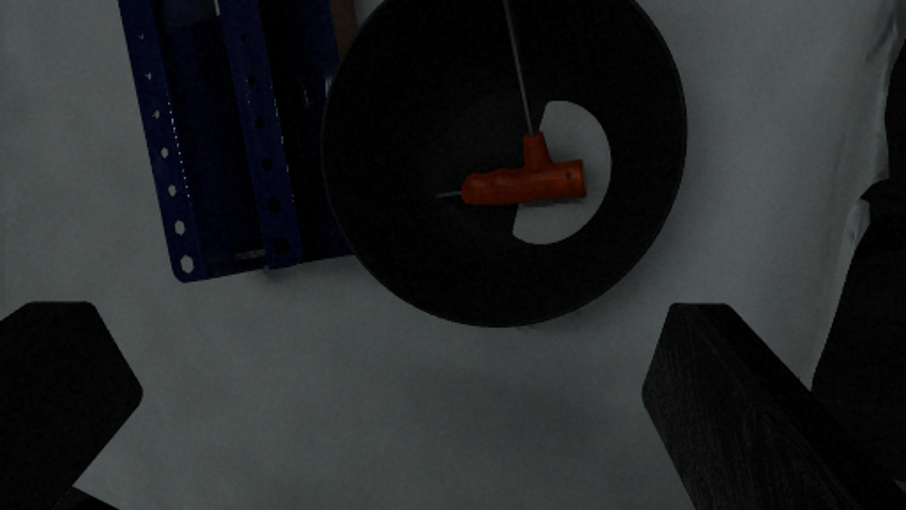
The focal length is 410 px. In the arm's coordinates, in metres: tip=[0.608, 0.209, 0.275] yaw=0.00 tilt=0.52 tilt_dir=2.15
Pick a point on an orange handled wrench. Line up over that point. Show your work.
Orange handled wrench: at (498, 188)
Going straight down, the gripper lands at: (526, 233)
Error right in the picture ~ -0.014 m
Error up in the picture ~ 0.027 m
Picture right, in the arm's axes = (cos(yaw), sin(yaw)) = (cos(0.00), sin(0.00)) = (1.000, 0.000)
Picture up, in the arm's axes = (-sin(yaw), cos(yaw)) = (0.000, 1.000)
Move = error right * picture right + error up * picture up = -0.014 * (1.000, 0.000) + 0.027 * (0.000, 1.000) = (-0.014, 0.027) m
Target = tip + move = (0.608, 0.209) + (-0.014, 0.027) = (0.594, 0.236) m
Length of the move = sqrt((-0.014)**2 + 0.027**2) = 0.030 m
Lined up before moving (within 0.02 m)? 0.030 >= 0.02, so no
